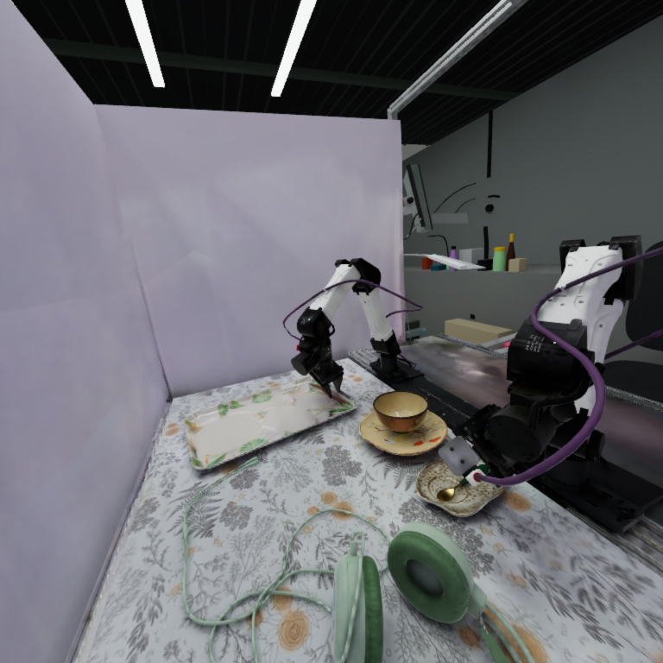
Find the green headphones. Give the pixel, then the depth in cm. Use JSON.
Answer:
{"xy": [438, 596], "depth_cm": 35.4}

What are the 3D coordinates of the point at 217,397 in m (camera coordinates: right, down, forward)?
(-0.404, 0.233, 1.039)

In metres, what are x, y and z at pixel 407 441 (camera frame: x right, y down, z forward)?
(0.176, 0.254, 0.678)

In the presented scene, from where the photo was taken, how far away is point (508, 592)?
382 millimetres

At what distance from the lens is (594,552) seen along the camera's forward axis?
41.8 cm

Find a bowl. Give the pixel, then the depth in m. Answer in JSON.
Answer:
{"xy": [392, 409], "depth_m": 0.770}

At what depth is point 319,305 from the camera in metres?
0.80

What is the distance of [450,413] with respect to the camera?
0.80 meters

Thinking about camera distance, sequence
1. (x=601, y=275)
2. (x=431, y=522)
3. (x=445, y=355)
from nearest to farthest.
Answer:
(x=601, y=275) < (x=431, y=522) < (x=445, y=355)

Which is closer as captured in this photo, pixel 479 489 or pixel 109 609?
pixel 109 609

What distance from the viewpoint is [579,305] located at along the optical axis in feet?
1.25

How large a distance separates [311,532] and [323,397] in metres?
0.47

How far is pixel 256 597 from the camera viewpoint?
406mm

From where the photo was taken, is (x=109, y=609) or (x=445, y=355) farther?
(x=445, y=355)

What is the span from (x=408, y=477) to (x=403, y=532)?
0.22m

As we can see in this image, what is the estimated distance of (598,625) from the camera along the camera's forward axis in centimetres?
34.2

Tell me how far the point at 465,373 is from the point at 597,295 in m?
0.67

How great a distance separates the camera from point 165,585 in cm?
43.4

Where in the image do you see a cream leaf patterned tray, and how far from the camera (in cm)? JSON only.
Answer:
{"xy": [275, 417], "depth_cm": 85.5}

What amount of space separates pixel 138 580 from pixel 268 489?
0.756 ft
